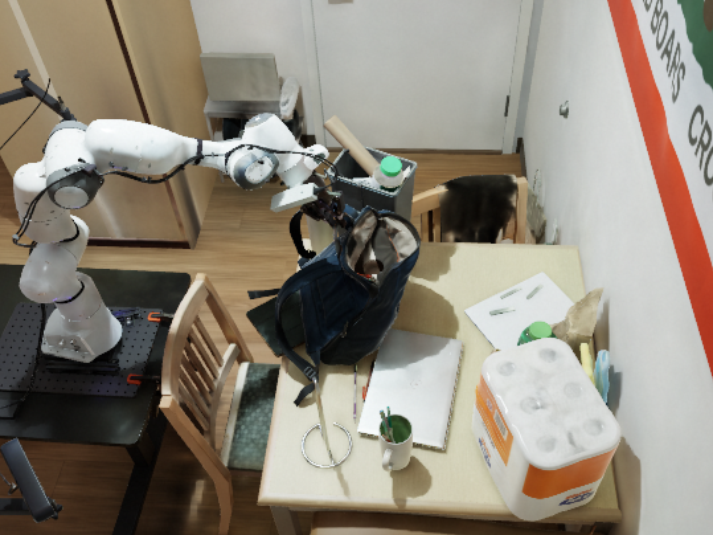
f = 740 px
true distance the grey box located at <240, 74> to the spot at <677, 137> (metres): 2.35
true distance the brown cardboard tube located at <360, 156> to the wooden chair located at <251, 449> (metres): 0.95
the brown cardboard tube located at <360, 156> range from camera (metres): 2.15
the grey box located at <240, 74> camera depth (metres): 3.39
